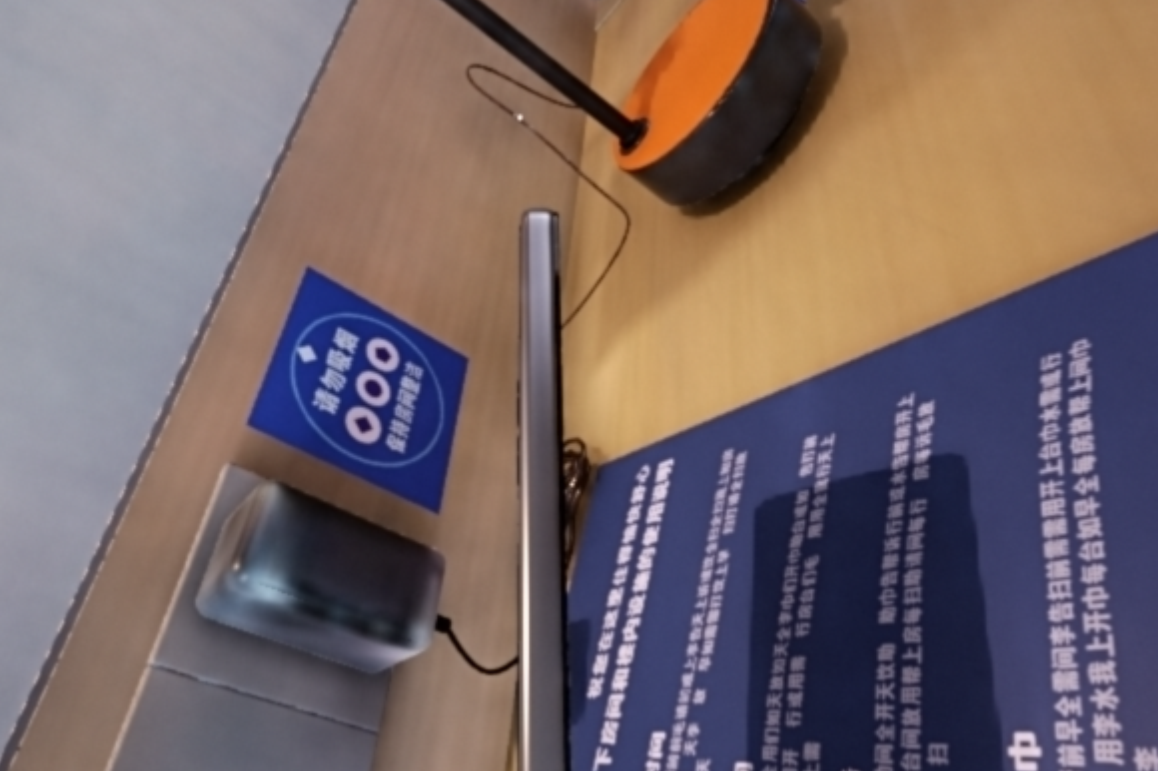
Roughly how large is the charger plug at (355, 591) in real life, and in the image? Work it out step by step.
Real size: about 9.2 cm
Edge pixels: (217, 539), (451, 627)
Size in pixels = sqrt((451 - 217)^2 + (627 - 539)^2) = 250 px
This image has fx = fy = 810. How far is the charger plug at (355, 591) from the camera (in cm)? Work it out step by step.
Depth = focal length * real size / size in pixels = 810 * 9.2 / 250 = 29.8 cm
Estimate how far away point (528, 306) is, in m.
0.164
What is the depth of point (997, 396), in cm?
22.4
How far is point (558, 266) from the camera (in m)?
0.168
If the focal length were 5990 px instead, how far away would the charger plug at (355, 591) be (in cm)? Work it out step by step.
Depth = focal length * real size / size in pixels = 5990 * 9.2 / 250 = 220.4 cm
